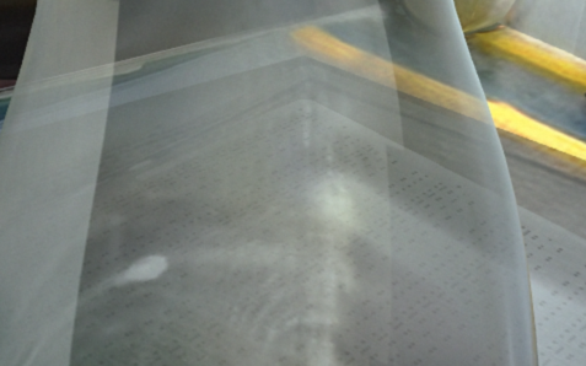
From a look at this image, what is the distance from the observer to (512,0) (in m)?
0.630

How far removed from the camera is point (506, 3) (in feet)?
2.063

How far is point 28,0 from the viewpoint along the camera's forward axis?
1.459m

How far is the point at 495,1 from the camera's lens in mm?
620

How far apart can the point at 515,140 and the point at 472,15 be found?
152 mm

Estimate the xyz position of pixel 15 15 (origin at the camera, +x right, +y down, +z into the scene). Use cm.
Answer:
(-52.3, -31.6, 139.3)

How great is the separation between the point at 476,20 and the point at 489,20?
0.020m

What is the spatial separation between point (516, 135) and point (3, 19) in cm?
113.7

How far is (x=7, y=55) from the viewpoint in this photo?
1.143 metres

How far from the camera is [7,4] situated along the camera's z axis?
56.75 inches

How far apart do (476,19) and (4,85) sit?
0.697m

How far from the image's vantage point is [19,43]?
118.2cm

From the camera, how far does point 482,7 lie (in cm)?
61.7

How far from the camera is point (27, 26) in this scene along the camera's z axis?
1243mm

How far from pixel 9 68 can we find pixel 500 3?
2.524 feet

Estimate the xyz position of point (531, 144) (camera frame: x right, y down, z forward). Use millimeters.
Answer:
(165, -27, 513)

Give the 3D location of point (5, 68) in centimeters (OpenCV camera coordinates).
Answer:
(-43.0, -17.2, 110.6)
